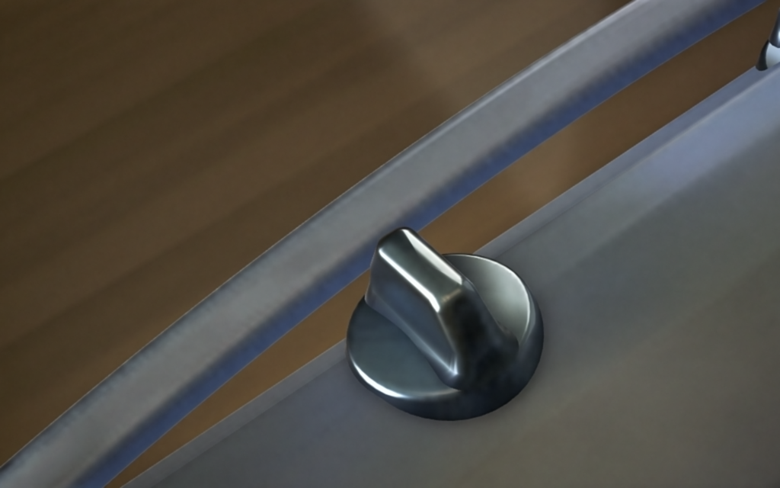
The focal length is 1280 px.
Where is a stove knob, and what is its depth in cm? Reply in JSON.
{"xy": [488, 324], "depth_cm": 26.6}
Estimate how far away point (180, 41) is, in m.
1.422
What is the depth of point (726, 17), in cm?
40.9
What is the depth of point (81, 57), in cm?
141.2
